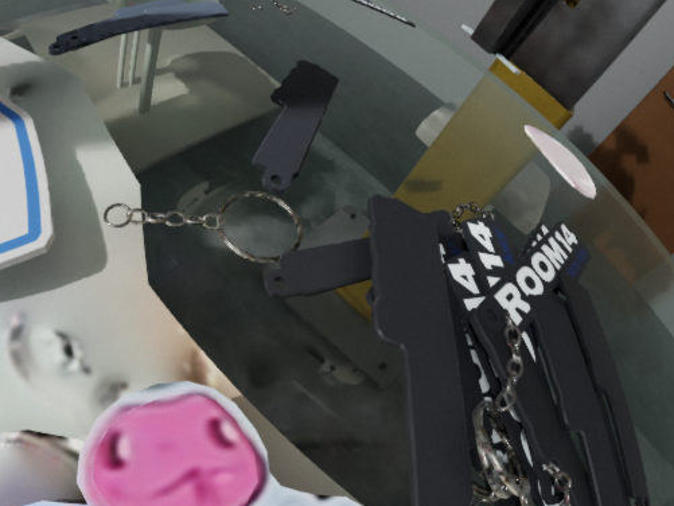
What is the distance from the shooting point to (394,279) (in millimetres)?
94

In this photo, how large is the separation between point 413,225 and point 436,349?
3.8 cm

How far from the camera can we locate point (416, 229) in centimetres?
10.8

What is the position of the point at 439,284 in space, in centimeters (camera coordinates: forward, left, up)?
(9.9, -2.7, -0.8)

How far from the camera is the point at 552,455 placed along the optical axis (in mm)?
74

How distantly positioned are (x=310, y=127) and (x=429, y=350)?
0.096 metres

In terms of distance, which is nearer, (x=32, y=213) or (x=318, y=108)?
(x=32, y=213)

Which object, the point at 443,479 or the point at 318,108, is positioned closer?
the point at 443,479

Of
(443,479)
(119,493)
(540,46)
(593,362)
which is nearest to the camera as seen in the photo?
(119,493)

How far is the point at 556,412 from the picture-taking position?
8.6 cm

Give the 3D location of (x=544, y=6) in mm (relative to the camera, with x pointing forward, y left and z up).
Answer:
(217, -152, 188)

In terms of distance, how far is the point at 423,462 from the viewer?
2.69 inches

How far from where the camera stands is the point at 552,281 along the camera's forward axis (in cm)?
11.7

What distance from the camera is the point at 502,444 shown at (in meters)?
0.086

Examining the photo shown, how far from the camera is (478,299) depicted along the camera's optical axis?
0.344 ft

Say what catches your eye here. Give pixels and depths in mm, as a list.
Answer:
- black keychain tag (302, 123): 141 mm

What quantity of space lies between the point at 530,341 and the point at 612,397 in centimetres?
3.7

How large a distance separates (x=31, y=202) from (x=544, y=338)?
14.5cm
